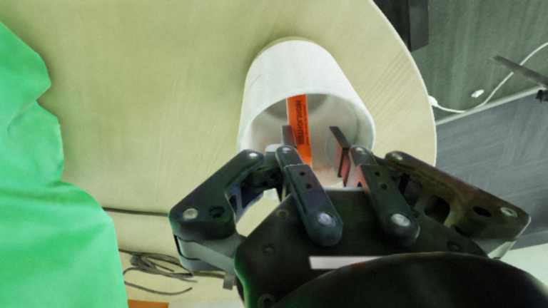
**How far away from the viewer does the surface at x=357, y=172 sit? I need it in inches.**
approx. 4.3 inches

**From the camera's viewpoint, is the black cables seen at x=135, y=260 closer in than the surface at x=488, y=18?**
yes

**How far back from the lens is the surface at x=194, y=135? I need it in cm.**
approx. 27.7 centimetres

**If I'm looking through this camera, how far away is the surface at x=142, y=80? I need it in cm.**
approx. 22.8 centimetres

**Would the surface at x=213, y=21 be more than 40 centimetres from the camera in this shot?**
no

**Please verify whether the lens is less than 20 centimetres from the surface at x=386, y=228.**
yes

